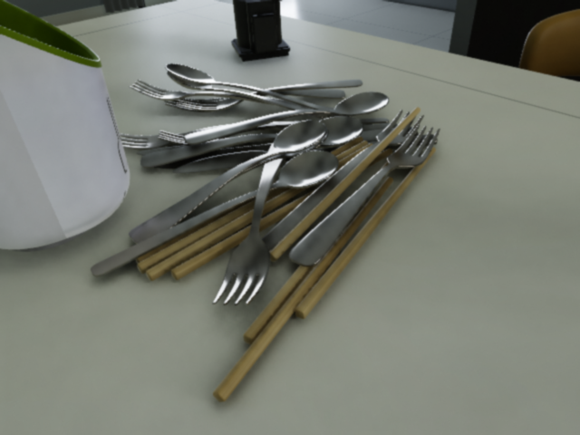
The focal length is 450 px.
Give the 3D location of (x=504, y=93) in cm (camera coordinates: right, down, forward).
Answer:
(21.2, -12.3, 45.0)

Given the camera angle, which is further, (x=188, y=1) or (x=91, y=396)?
(x=188, y=1)

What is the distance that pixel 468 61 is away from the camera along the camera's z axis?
0.530 meters

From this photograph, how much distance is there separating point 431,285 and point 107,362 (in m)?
0.170

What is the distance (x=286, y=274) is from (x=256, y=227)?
0.035 metres

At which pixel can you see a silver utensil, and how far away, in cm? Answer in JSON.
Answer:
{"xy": [179, 153], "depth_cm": 35.9}

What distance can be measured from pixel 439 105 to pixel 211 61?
0.292 m

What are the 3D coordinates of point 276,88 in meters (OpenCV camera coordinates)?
(-0.013, -0.125, 0.439)

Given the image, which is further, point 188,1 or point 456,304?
point 188,1

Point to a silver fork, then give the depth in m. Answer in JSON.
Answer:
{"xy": [250, 260], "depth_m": 0.261}

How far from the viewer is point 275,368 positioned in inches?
8.28

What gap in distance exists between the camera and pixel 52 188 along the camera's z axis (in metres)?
0.248

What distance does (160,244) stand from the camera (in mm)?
271

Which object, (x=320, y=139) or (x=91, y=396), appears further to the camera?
(x=320, y=139)

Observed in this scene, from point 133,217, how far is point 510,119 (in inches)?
12.97

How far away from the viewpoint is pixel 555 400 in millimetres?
192

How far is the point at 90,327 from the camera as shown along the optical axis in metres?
0.235

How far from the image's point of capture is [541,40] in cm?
88.8

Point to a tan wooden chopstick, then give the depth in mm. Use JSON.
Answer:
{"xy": [314, 217], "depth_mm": 286}

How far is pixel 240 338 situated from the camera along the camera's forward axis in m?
0.225
